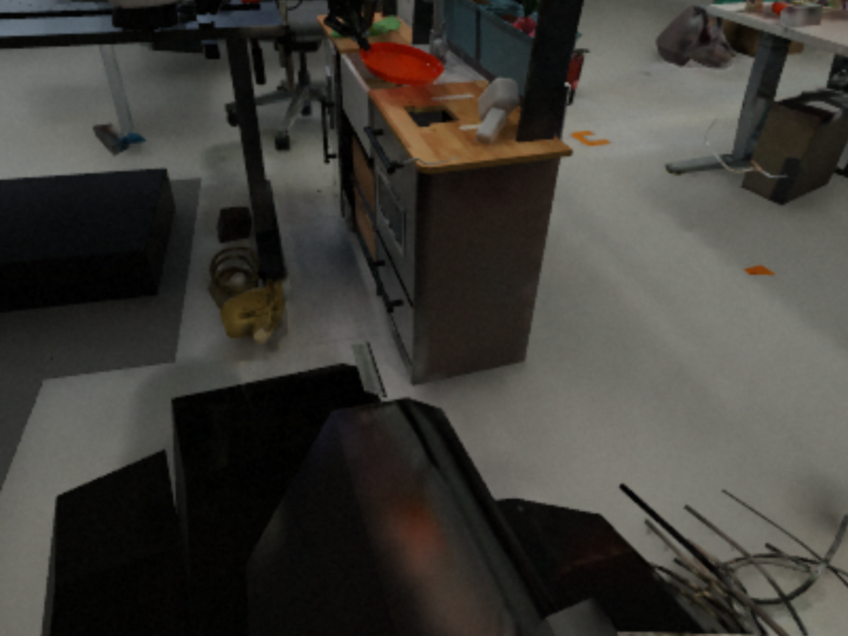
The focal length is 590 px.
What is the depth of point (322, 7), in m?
2.176
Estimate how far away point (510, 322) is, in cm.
131.7
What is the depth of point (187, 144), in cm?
240.4
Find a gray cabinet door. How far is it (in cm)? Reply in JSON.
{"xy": [328, 104], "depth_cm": 167.7}
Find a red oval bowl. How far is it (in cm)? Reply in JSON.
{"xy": [415, 62], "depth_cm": 130.9}
